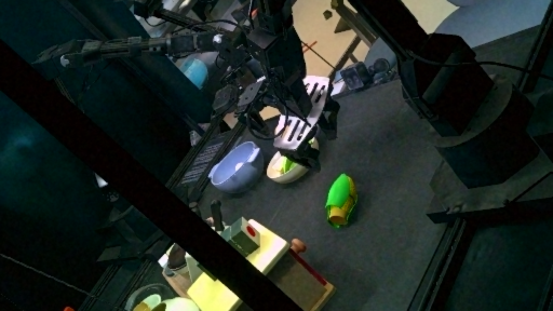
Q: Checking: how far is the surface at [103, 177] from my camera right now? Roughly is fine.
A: ~21 in
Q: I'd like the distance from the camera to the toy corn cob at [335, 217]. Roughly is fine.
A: ~47 in
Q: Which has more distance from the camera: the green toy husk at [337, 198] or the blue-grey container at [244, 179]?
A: the blue-grey container
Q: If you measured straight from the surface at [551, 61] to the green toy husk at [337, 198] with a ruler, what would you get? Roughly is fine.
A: ~15 in
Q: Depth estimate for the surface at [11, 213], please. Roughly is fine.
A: ~68 in
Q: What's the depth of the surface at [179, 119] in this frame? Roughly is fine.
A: ~77 in
